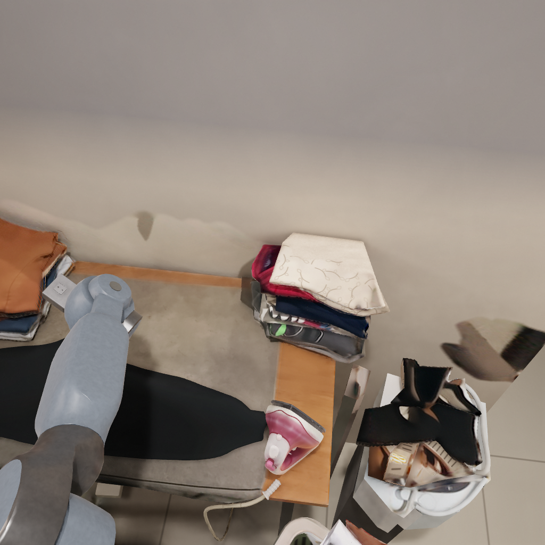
### How much extra distance from the camera does the black cloth at (462, 449) have compared with the folded cream garment at (356, 293) (cm)?
15.1

### Give the 3D distance separating the black cloth at (462, 449) and the spot at (412, 174). (Unit: cm)
60.8

### What's the camera's distance to the spot at (367, 487) (cm)?
120.3

### For the spot at (412, 174) and the spot at (402, 474), whose distance to the camera is larger?
spot at (402, 474)

### Please report the distance between the lens and the spot at (341, 230). (Unit: cm)
105.7

### Which is nearer to us in this shot, the spot at (339, 130) or the spot at (363, 504)?
spot at (339, 130)

